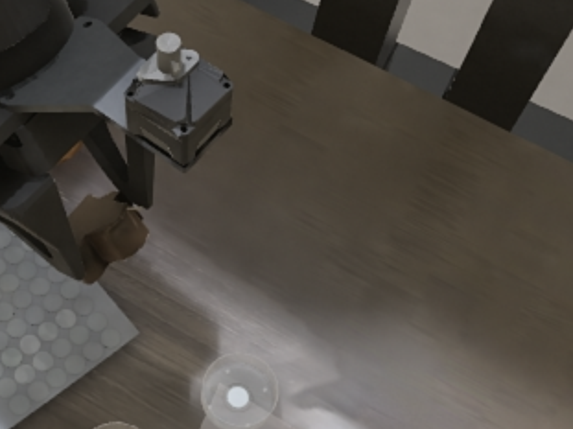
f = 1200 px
1. How far back from the lens is pixel (10, 181)? No need to be exact.
About 42 cm
2. How far back from the lens is pixel (268, 282)? No need to be exact.
About 62 cm
3. How far back from the lens is pixel (367, 43)? No need to be exact.
About 75 cm
4. How far back from the lens is pixel (492, 183)? No need to be exact.
About 66 cm
5. How far back from the lens is pixel (435, 21)? No need to be exact.
About 163 cm
